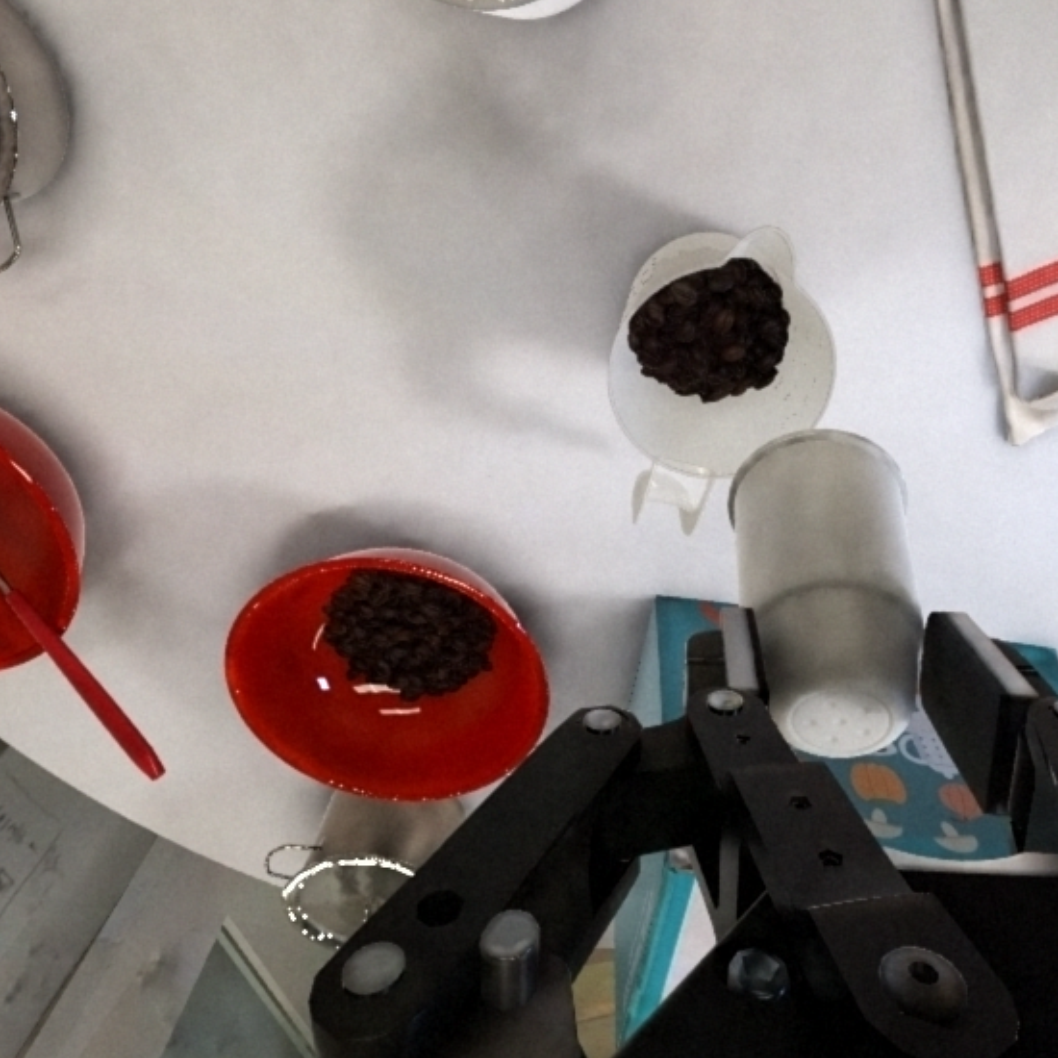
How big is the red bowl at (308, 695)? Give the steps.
Actual size ≈ 16.0 cm
Opposite edges: (225, 675), (546, 675)
Size in the image = 546 - 225 = 321 px
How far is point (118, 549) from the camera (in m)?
0.432
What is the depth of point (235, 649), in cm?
39.1
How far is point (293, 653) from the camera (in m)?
0.436
